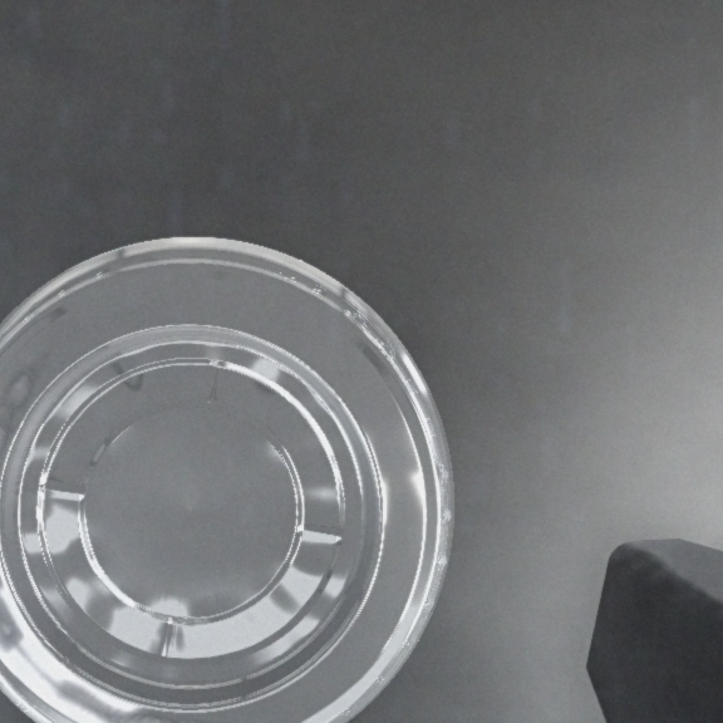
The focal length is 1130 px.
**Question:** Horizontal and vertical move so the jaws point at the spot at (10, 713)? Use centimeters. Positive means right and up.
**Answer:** (-1.4, -2.1)

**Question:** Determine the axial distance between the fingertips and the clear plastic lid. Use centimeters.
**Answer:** 2.0

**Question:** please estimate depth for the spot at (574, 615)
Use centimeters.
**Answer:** 10.2

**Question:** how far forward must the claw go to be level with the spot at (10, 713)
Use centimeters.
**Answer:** 1.8

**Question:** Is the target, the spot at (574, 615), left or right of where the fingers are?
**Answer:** right

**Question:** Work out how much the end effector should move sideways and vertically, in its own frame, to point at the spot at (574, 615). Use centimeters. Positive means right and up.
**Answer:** (3.6, -1.3)

